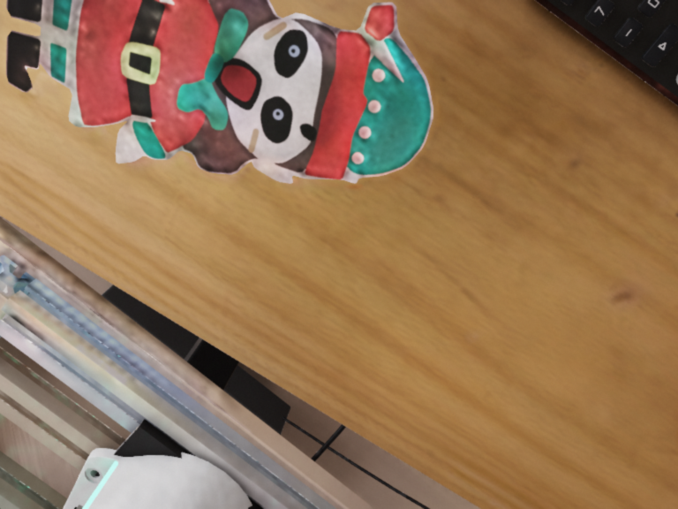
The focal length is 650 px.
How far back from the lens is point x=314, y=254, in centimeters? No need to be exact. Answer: About 27 cm.
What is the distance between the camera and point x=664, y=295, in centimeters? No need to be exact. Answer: Roughly 25 cm from the viewpoint.
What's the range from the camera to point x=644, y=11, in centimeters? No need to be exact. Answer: Its depth is about 20 cm.
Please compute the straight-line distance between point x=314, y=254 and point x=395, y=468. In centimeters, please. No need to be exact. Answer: My estimate is 134 cm.
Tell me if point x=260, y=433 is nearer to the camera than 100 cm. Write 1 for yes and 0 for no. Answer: 1
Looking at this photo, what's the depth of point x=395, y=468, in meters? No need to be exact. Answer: Approximately 1.51 m.
